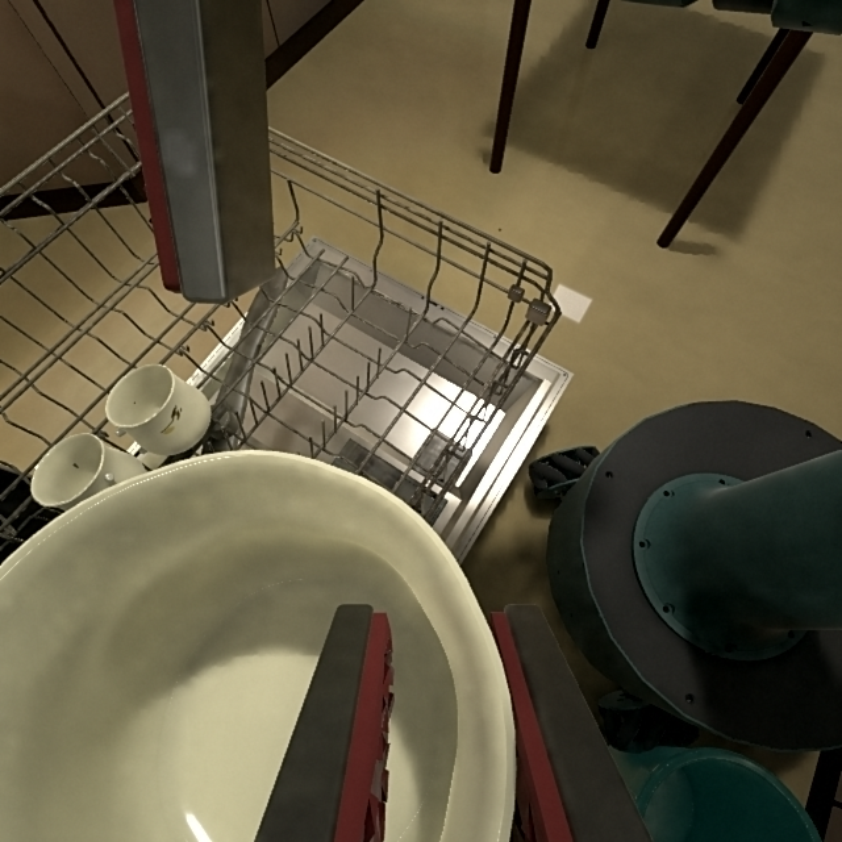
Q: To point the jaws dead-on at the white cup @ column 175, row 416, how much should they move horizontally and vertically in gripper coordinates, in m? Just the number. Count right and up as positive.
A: -0.219, -0.025
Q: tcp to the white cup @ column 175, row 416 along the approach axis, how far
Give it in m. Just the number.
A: 0.351
